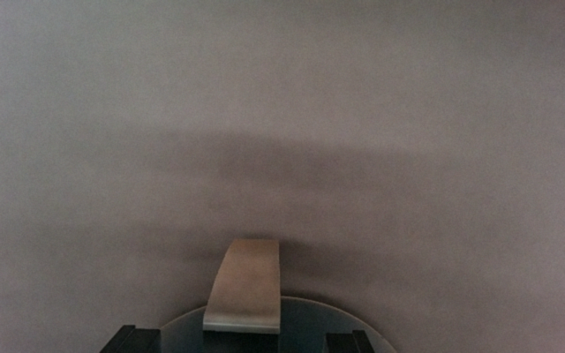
How much lateral travel brings the tool tip in line with pixel <178, 40>? -> Left 63 mm
Give the horizontal offset in the image from the fingertips to pixel <525, 102>. -> Right 204 mm
how far away is pixel <178, 40> from the camera in this shot -> 310 mm
Does pixel <534, 307> lie left or right of the jaws? -> Right
